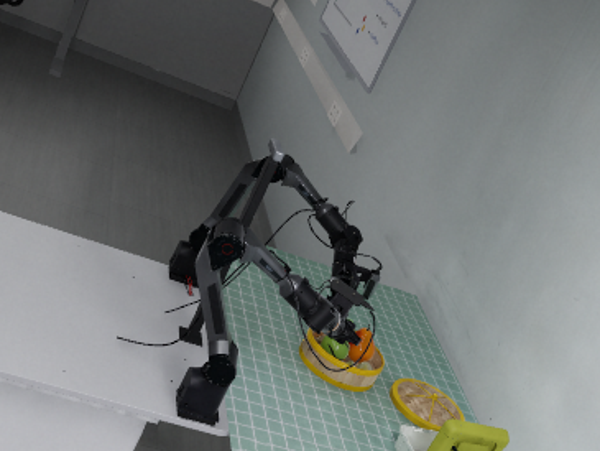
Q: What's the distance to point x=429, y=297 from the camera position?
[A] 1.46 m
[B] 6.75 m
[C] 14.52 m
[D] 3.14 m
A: [D]
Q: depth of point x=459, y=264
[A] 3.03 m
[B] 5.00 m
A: [A]
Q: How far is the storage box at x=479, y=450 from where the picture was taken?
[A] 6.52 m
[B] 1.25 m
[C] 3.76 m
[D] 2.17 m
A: [D]
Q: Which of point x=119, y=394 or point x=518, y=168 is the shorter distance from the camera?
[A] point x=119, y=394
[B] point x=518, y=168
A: [A]
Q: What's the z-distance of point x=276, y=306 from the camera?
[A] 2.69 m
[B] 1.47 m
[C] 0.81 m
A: [A]
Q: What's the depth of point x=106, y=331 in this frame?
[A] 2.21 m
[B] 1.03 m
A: [A]
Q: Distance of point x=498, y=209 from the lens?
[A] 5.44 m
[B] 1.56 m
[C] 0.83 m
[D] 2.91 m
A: [D]
